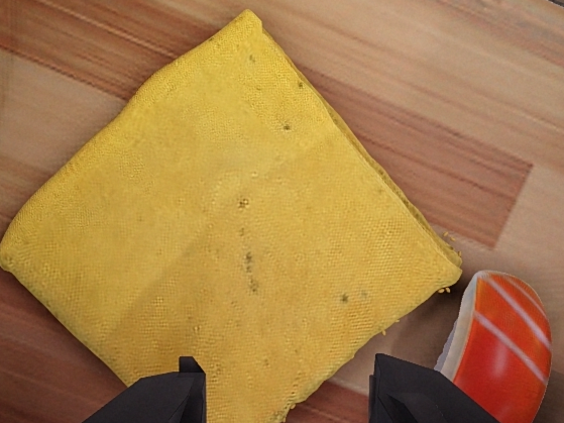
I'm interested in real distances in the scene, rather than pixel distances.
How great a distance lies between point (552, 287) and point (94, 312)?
0.14 m

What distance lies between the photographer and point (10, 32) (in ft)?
0.67

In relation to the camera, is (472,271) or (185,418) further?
(472,271)

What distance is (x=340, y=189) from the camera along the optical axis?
20.7 cm

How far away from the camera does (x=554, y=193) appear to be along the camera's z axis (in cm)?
22.2

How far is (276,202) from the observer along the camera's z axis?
0.20 m

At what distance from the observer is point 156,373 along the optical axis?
211 millimetres

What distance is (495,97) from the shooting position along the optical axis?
0.710 ft

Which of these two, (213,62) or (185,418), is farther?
(213,62)

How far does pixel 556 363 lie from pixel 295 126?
118mm

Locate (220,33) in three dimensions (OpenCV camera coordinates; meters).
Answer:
(-0.017, -0.050, 0.198)

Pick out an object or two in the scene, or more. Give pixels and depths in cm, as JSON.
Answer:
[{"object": "yellow cloth", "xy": [234, 192], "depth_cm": 20.2}]

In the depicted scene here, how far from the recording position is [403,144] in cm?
21.7

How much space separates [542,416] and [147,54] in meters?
0.17

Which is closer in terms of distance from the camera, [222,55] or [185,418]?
[185,418]

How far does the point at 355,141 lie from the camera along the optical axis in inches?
8.39

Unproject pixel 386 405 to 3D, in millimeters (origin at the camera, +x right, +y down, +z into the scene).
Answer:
(16, 30, 107)

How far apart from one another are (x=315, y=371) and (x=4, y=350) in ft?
0.32
